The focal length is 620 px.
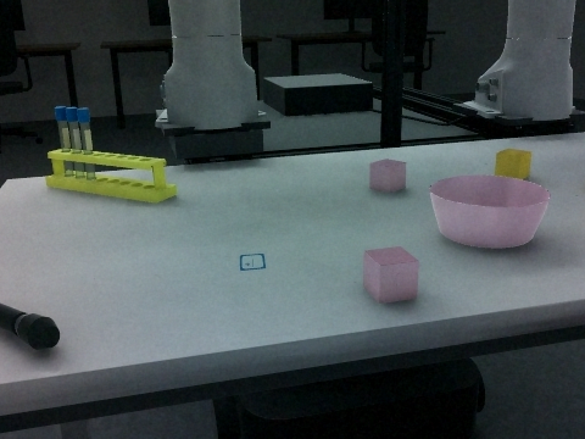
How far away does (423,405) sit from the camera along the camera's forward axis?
1.338 meters

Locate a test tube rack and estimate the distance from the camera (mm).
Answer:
(127, 184), 834 mm

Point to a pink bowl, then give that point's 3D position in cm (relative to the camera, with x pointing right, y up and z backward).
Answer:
(478,215), at (17.9, 0.4, -60.7)

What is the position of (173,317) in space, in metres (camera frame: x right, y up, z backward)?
(-0.096, -0.079, -0.501)

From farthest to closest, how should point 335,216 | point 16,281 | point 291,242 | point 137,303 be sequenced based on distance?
1. point 335,216
2. point 291,242
3. point 16,281
4. point 137,303

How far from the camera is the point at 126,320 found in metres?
0.498

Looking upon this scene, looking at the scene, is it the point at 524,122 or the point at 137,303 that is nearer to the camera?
the point at 137,303

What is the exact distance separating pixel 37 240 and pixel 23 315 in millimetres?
233

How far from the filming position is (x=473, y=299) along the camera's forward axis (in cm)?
52.2

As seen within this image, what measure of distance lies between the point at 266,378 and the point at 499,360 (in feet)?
4.894

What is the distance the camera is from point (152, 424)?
157.8 cm

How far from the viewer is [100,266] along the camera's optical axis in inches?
23.80

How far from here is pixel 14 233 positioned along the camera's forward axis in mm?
701

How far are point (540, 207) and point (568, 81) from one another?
64.3 centimetres

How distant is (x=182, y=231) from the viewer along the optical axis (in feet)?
2.285

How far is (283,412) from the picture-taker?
1.284 meters

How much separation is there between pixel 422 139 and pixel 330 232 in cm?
62.6

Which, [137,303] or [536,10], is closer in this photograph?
[137,303]

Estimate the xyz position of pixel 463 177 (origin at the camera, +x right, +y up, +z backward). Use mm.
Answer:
(192, 47, -706)
